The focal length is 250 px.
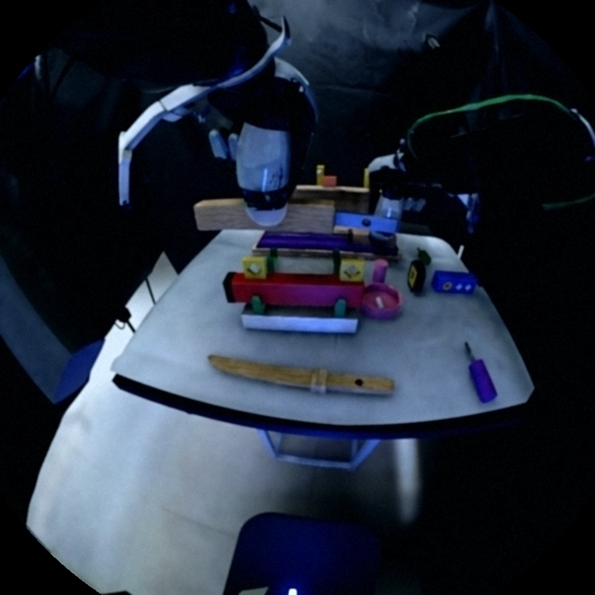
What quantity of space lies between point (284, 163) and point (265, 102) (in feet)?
0.151

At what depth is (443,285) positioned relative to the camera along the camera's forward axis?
31.6cm

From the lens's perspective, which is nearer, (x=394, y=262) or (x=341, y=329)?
(x=341, y=329)

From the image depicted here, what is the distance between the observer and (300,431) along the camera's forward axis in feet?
0.653

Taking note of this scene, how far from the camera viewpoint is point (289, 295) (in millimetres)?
257

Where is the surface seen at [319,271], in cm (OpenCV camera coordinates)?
(3.0, -3.6, 33.5)

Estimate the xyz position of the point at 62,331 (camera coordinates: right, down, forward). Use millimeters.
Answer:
(-44, 6, 30)

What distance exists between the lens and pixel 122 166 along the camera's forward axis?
114mm

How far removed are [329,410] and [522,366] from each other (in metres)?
0.258

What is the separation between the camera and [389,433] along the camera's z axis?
0.185m

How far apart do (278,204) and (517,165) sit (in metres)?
0.204

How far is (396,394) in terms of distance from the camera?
210 millimetres

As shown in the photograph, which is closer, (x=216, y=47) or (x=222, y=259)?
(x=216, y=47)

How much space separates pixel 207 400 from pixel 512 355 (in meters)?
0.367

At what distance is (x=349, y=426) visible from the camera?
0.192 meters

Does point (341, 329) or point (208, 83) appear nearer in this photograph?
point (208, 83)

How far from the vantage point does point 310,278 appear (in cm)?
25.4
